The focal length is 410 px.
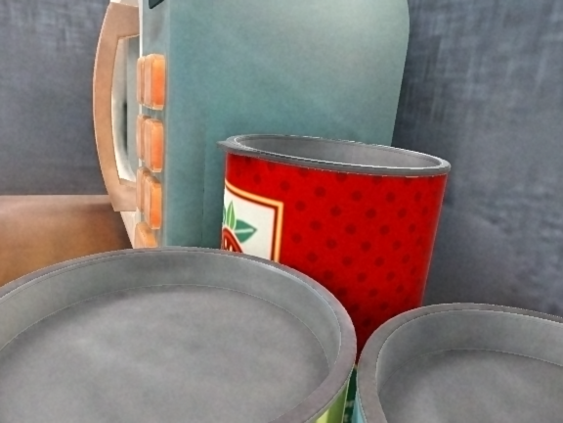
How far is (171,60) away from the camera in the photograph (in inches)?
5.11

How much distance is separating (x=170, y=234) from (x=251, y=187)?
56mm

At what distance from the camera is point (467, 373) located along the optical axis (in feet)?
0.249

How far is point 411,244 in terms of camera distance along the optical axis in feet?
0.324

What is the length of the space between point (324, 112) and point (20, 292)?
11.3 cm

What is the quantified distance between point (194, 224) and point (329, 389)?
0.316ft

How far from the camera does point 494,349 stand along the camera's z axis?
0.274 ft

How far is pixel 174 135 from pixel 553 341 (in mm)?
115

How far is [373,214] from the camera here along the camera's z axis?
9.2cm

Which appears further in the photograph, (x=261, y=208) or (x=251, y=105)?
(x=251, y=105)

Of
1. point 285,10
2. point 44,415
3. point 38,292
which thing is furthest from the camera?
point 285,10

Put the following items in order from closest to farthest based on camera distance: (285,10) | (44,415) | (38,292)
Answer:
(44,415) → (38,292) → (285,10)

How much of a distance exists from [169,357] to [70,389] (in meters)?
0.016

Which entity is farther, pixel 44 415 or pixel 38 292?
pixel 38 292

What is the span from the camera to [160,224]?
0.155 m

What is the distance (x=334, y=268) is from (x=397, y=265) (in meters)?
0.016

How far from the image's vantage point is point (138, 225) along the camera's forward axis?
0.182 m

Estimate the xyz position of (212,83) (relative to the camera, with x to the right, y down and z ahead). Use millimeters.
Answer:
(-22, -41, 132)

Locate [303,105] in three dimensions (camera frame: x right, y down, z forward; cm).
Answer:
(0.8, -3.8, 15.0)

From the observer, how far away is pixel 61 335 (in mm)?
78

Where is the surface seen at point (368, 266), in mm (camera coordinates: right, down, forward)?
(20, 13, 95)

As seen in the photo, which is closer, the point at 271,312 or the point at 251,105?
the point at 271,312

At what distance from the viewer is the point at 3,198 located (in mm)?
303
